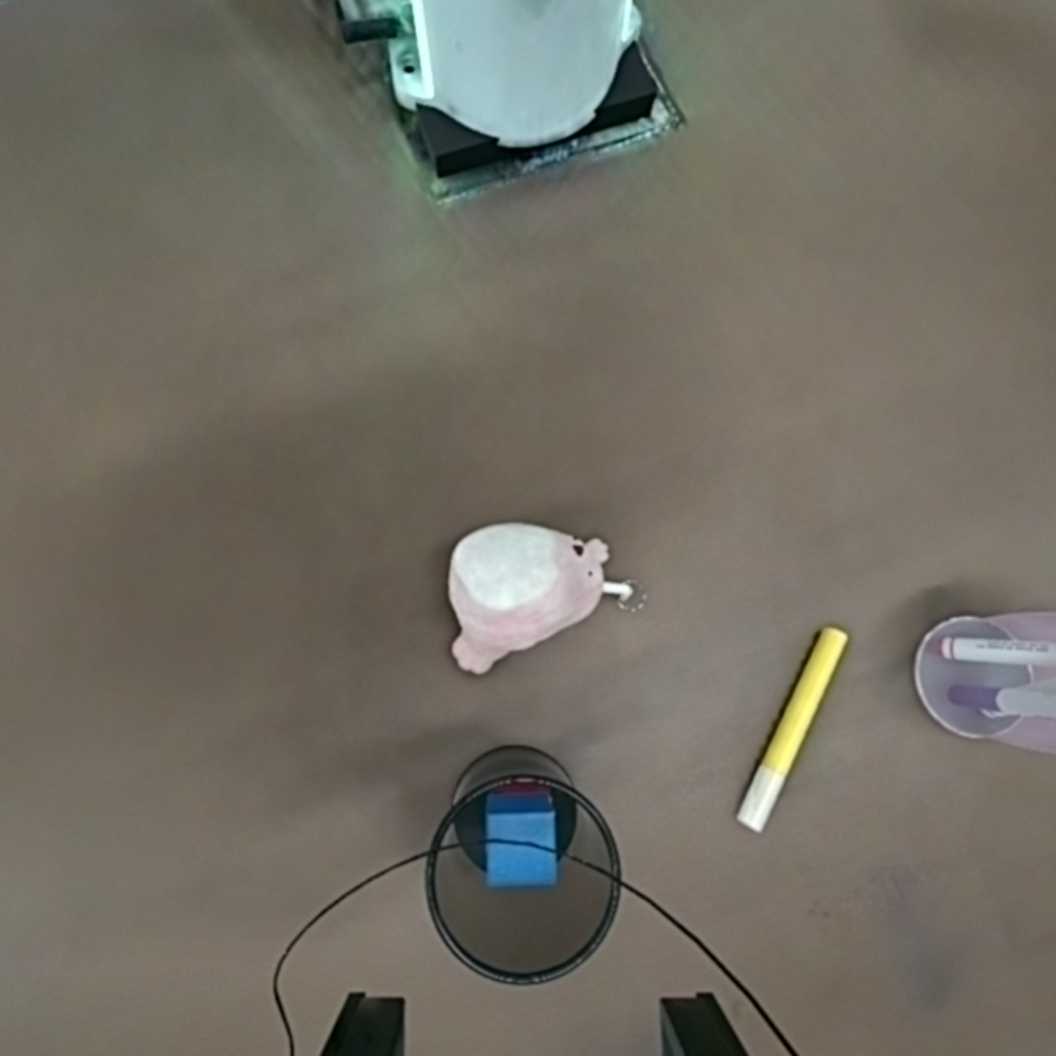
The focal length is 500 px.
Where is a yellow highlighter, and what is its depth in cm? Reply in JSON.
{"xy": [831, 641], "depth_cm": 33.1}
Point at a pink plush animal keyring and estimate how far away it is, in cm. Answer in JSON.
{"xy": [528, 594], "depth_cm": 27.5}
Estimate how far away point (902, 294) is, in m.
0.38
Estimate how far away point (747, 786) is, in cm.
33.1
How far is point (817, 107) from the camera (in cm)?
39.4
